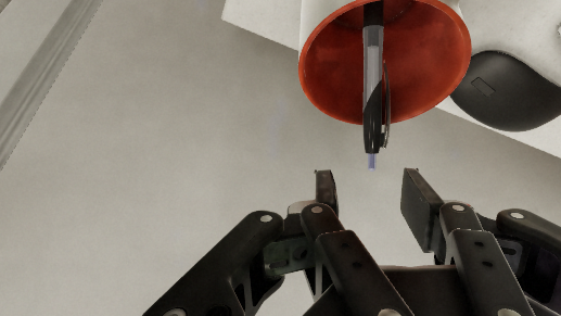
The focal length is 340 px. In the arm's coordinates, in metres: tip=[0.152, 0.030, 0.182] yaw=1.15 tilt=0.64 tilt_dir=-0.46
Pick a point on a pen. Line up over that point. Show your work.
Pen: pixel (370, 99)
Spot straight below the gripper: (352, 29)
Offset right in the picture: about 0.004 m
Offset up in the picture: about 0.013 m, after correcting for the viewing angle (in raw pixels, the point is below the landing spot)
Picture right, in the arm's axes = (cos(yaw), sin(yaw)) = (cos(1.15), sin(1.15)) = (0.408, 0.913)
Picture up, in the arm's axes = (-sin(yaw), cos(yaw)) = (-0.913, 0.408)
Move = offset right * picture right + offset up * picture up = 0.004 * (0.408, 0.913) + 0.013 * (-0.913, 0.408) = (-0.010, 0.009) m
New position = tip + move = (0.152, 0.030) + (-0.010, 0.009) = (0.142, 0.039) m
Length of the move = sqrt((-0.010)^2 + 0.009^2) = 0.013 m
Lined up before moving (within 0.02 m)? 0.013 < 0.02, so yes
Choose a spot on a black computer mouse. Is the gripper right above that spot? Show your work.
Black computer mouse: pixel (487, 95)
Spot straight below the gripper: (352, 29)
Offset right in the picture: about 0.116 m
Offset up in the picture: about -0.050 m
Picture right, in the arm's axes = (cos(yaw), sin(yaw)) = (cos(1.15), sin(1.15)) = (0.408, 0.913)
Picture up, in the arm's axes = (-sin(yaw), cos(yaw)) = (-0.913, 0.408)
Move = offset right * picture right + offset up * picture up = 0.116 * (0.408, 0.913) + (-0.050) * (-0.913, 0.408) = (0.093, 0.086) m
New position = tip + move = (0.152, 0.030) + (0.093, 0.086) = (0.245, 0.116) m
Length of the move = sqrt(0.093^2 + 0.086^2) = 0.127 m
Lined up (within 0.02 m)? 0.127 >= 0.02, so no
